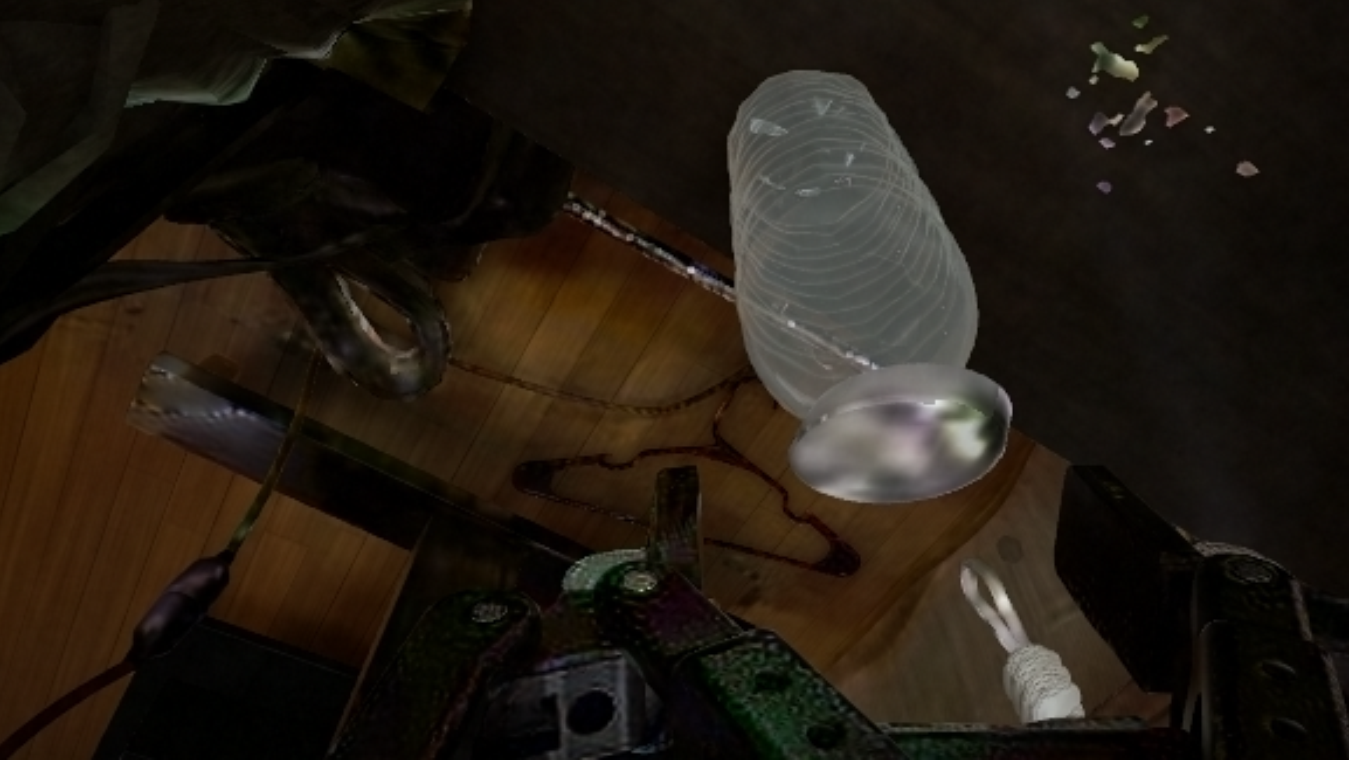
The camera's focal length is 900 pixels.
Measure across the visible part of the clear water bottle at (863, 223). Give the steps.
Real size ≈ 5.7 cm
Endpoints: (736, 264), (935, 201)
Size in pixels = √((935 - 736)² + (264 - 201)²) = 209 px
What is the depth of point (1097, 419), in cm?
42.0
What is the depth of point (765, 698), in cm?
8.5
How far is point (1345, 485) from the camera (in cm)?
44.1
